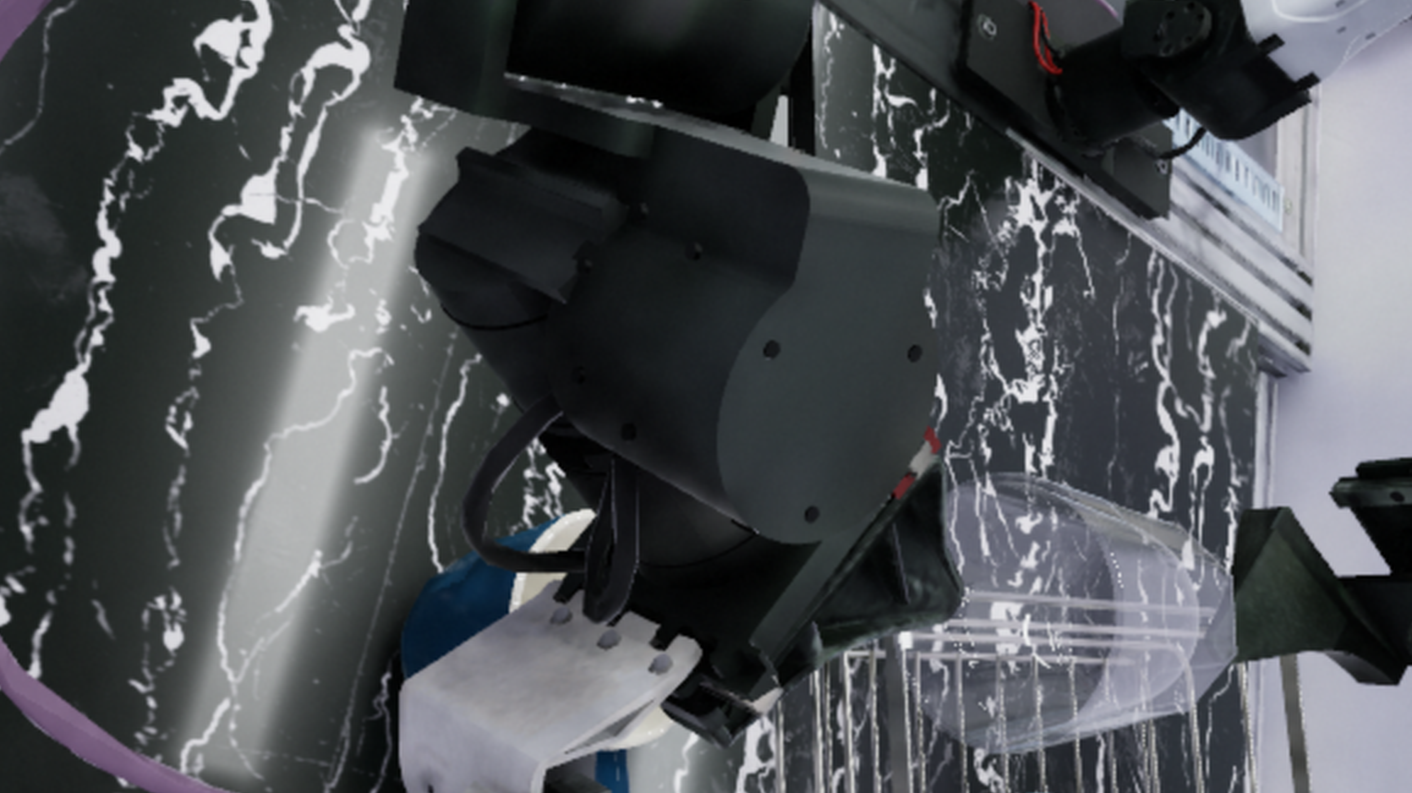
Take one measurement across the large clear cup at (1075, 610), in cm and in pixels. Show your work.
Real span: about 7.6 cm
Edge pixels: (1029, 750), (1111, 504)
Span in the image = sqrt((1111 - 1029)^2 + (750 - 504)^2) = 259 px
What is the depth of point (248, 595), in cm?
54.5
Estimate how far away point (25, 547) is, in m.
0.50
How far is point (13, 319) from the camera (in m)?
0.51
